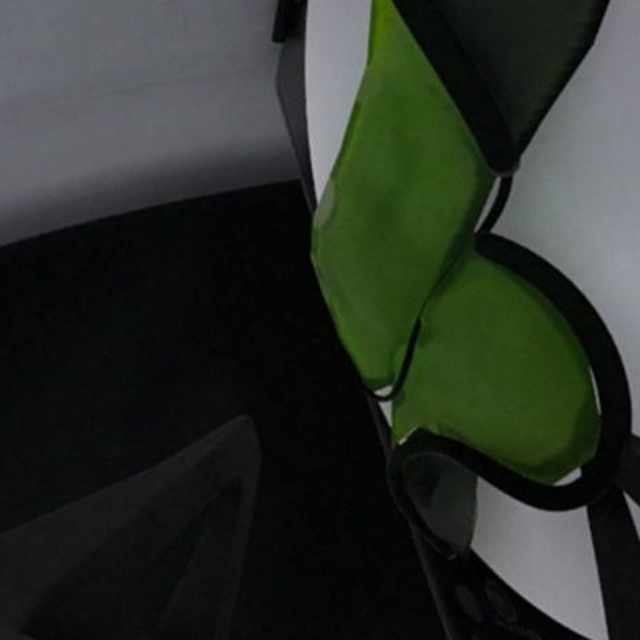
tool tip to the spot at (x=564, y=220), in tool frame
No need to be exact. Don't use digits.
three centimetres right, then five centimetres up, then two centimetres forward
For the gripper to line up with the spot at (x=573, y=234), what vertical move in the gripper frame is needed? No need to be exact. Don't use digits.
five centimetres up
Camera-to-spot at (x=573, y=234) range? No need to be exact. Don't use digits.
ten centimetres
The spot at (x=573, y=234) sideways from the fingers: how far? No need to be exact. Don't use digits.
three centimetres right
